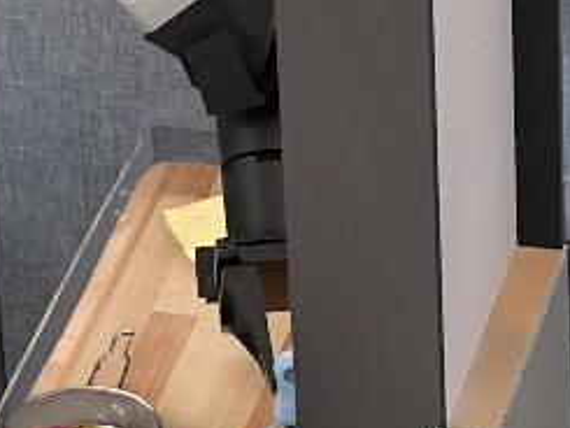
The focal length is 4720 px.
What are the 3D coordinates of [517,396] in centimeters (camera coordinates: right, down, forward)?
(14.5, 11.4, 294.2)

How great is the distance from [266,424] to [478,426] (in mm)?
130

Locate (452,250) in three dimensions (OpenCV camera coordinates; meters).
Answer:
(0.101, 0.022, 2.847)

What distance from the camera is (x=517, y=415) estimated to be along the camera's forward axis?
2949 mm

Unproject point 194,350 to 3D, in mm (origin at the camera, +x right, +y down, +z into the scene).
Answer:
(-57, 86, 2968)

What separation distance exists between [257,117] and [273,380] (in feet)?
0.573

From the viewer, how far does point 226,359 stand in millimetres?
2957

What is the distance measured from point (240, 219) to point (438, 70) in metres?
0.167

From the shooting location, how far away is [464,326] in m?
2.906

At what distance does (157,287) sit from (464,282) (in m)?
0.236

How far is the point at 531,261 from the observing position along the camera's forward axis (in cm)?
303.4

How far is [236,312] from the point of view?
2.846 meters

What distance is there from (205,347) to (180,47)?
23.8 cm

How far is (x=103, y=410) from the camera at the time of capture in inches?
113.84

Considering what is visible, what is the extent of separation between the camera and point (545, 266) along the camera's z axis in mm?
3029

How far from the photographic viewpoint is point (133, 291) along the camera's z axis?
302.6 cm

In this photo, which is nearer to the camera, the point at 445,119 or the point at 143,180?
the point at 445,119

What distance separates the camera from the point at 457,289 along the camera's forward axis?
9.426 ft

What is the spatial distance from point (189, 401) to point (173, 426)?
0.093ft
